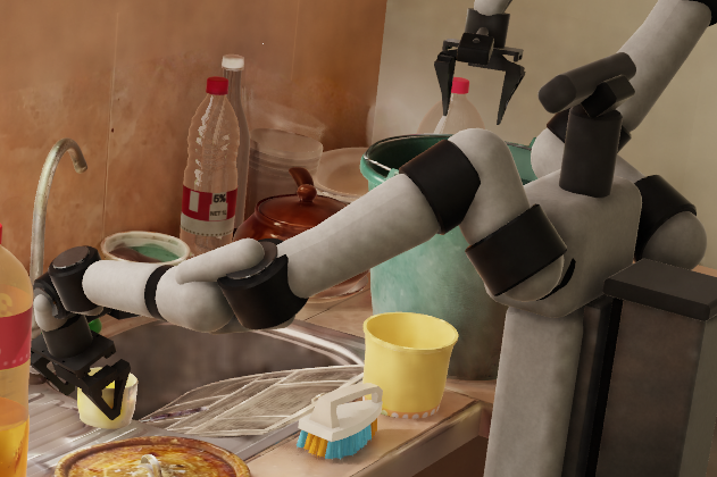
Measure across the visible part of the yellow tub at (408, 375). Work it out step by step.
Physical span ~ 11.0 cm
Edge pixels: (363, 365), (448, 365)
Span in the image = 448 - 363 = 85 px
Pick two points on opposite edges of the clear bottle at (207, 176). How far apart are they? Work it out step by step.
Physical span ~ 7.9 cm
Edge pixels: (184, 175), (237, 179)
Span in the image = sqrt((237 - 184)**2 + (179 - 175)**2) = 53 px
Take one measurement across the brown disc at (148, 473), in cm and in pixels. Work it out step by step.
Physical span ~ 23.3 cm
Edge pixels: (54, 473), (249, 473)
Span in the image = 249 - 54 = 195 px
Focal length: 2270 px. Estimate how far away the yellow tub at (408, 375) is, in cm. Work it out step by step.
Depth = focal length * physical span / span in the image = 2270 * 11.0 / 85 = 293.8 cm
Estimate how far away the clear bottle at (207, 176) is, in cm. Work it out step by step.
Depth = focal length * physical span / span in the image = 2270 * 7.9 / 53 = 338.4 cm
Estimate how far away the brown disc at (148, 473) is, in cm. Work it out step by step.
Depth = focal length * physical span / span in the image = 2270 * 23.3 / 195 = 271.2 cm
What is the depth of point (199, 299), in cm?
248.4
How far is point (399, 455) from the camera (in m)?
2.852
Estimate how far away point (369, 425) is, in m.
2.865
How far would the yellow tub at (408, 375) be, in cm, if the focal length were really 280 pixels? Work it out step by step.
Depth = focal length * physical span / span in the image = 280 * 11.0 / 85 = 36.2 cm
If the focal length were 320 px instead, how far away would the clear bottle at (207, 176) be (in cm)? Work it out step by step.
Depth = focal length * physical span / span in the image = 320 * 7.9 / 53 = 47.7 cm
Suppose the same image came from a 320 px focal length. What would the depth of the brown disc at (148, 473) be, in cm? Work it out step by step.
Depth = focal length * physical span / span in the image = 320 * 23.3 / 195 = 38.2 cm
